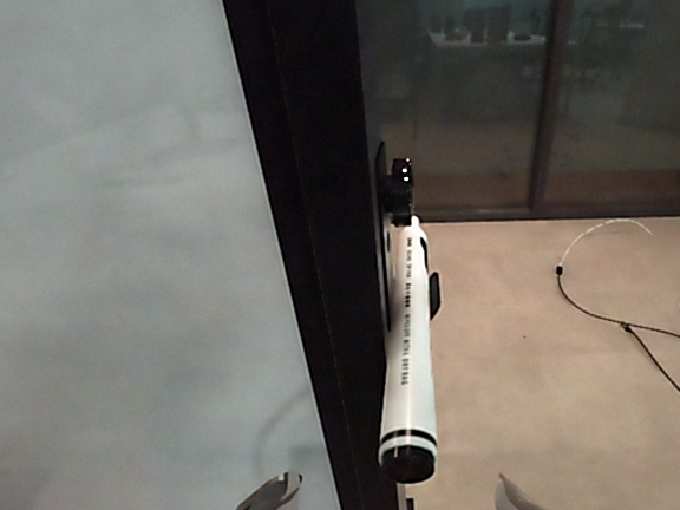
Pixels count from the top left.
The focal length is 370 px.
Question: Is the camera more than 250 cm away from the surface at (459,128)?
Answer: no

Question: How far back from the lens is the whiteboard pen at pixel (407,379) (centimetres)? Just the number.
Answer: 11.0

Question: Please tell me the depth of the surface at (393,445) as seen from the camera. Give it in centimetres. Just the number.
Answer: 9.6

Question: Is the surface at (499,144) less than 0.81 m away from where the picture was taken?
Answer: no

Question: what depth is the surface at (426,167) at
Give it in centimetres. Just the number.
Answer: 187.2

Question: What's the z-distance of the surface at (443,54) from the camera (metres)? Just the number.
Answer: 1.575

